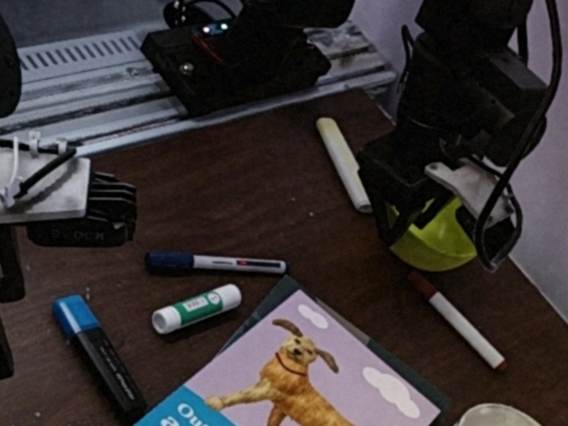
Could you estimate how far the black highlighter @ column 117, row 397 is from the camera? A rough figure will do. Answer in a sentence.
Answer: From the viewpoint of this photo, the black highlighter @ column 117, row 397 is 93 cm away.
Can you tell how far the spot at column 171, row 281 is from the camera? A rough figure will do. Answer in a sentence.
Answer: Measured from the camera, the spot at column 171, row 281 is 105 cm away.
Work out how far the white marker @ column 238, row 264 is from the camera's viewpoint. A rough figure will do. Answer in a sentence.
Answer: Looking through the camera, the white marker @ column 238, row 264 is about 108 cm away.
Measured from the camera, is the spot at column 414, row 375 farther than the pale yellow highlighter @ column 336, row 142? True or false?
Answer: false
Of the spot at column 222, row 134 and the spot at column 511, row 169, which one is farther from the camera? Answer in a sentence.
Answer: Comparing the spot at column 511, row 169 with the spot at column 222, row 134, the object at greater depth is the spot at column 222, row 134.
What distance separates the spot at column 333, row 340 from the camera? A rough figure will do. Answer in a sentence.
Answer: From the viewpoint of this photo, the spot at column 333, row 340 is 103 cm away.
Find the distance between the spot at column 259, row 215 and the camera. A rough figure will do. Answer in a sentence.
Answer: From where the picture was taken, the spot at column 259, row 215 is about 116 cm away.
